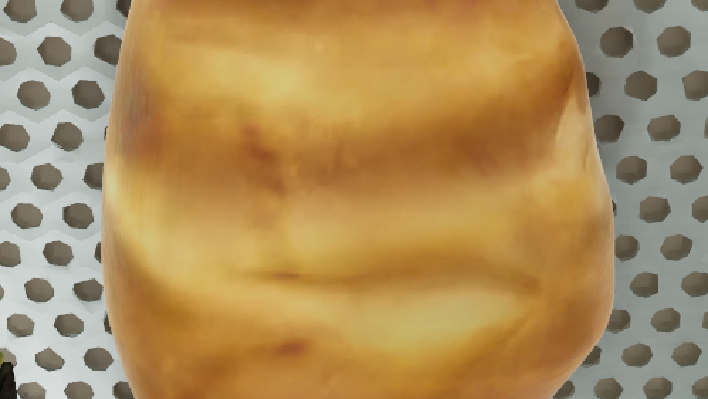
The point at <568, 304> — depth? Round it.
It's roughly 0.16 meters from the lens.
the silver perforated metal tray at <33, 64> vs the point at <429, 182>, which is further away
Looks like the silver perforated metal tray at <33, 64>.
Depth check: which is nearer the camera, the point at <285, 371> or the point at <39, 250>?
Closer: the point at <285, 371>
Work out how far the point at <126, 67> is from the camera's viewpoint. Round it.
0.16 meters or so.
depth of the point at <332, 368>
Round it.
Looks like 0.15 meters.
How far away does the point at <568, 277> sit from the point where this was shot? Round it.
Depth: 0.15 meters.
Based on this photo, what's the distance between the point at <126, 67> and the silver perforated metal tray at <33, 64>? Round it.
It's about 0.03 meters.
